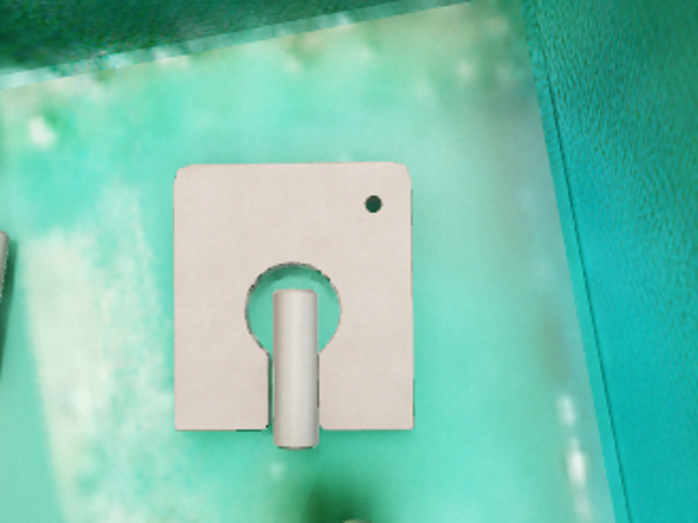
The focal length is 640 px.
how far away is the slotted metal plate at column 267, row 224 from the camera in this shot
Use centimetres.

13.4

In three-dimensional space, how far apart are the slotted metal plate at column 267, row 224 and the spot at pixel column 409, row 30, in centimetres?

5.4

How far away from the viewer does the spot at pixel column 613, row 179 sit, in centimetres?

12.2

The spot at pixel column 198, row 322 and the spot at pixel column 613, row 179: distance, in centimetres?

8.5

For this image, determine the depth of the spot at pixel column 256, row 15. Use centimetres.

14.1

